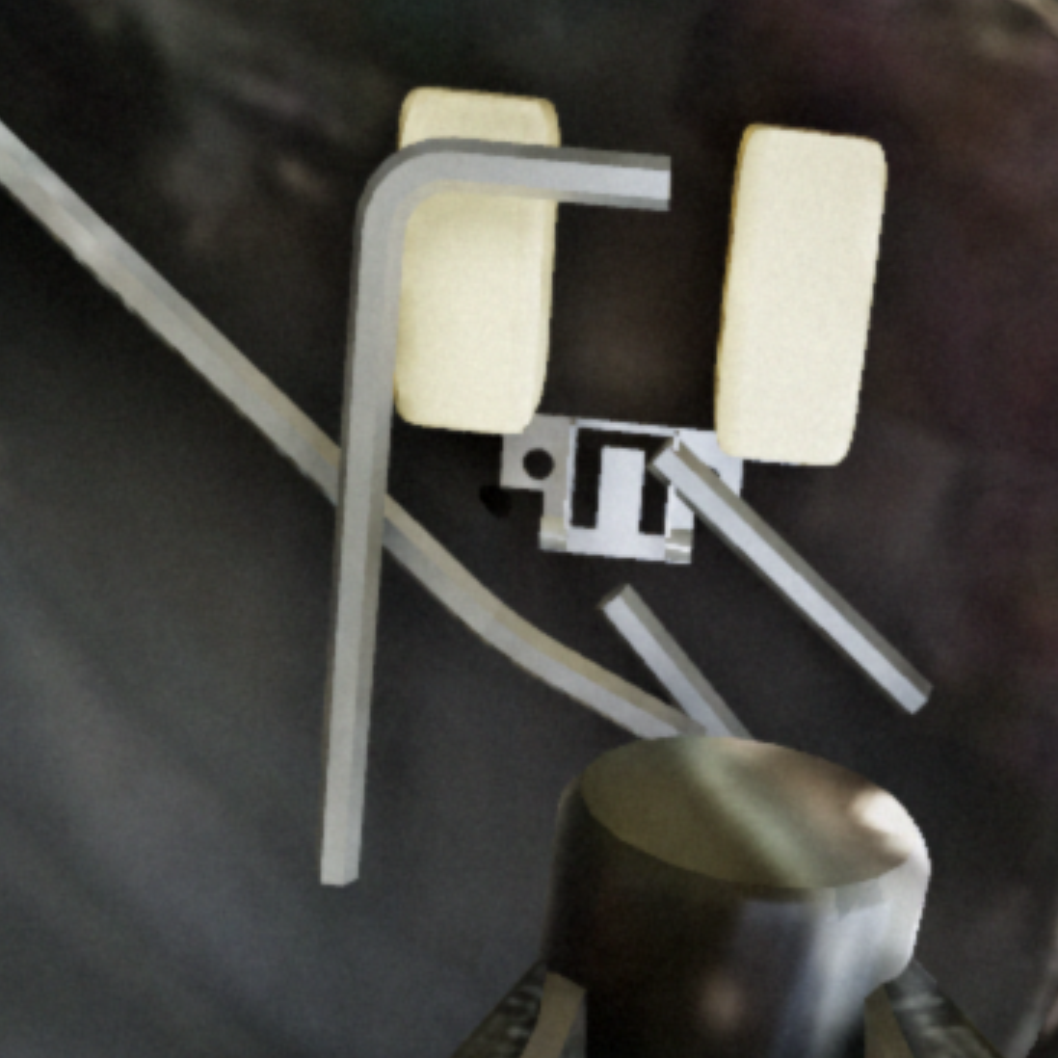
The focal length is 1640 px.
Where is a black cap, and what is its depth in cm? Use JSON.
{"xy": [703, 966], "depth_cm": 12.3}
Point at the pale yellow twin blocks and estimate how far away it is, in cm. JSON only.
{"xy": [790, 336], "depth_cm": 15.2}
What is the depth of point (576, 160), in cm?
13.8
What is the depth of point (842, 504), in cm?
17.2
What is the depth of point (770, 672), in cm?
17.9
